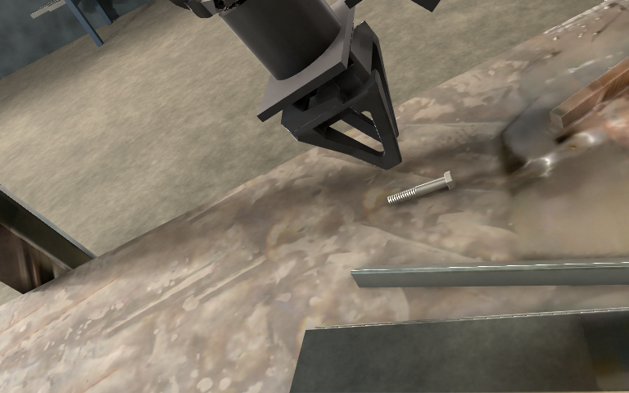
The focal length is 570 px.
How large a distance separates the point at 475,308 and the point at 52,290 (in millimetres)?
438

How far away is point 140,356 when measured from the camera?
0.457 m

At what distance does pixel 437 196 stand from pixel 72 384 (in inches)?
13.23

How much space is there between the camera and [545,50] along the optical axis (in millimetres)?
532

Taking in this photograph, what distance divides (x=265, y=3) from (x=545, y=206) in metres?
0.234

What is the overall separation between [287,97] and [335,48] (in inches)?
1.62

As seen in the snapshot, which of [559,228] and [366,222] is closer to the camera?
[559,228]

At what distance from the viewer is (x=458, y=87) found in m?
0.548

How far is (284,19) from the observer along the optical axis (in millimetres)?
333

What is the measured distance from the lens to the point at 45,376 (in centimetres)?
48.9

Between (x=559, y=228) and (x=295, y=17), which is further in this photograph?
(x=559, y=228)

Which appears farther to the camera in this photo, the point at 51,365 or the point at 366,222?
the point at 51,365

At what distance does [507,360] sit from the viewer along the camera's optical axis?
0.290 metres

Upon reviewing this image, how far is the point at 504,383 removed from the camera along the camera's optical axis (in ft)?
0.924

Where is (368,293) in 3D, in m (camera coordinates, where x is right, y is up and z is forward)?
(0.039, -0.070, 0.405)

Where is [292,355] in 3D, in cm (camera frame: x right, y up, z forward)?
(-1.5, -11.1, 39.3)

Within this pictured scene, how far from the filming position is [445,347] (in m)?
0.310
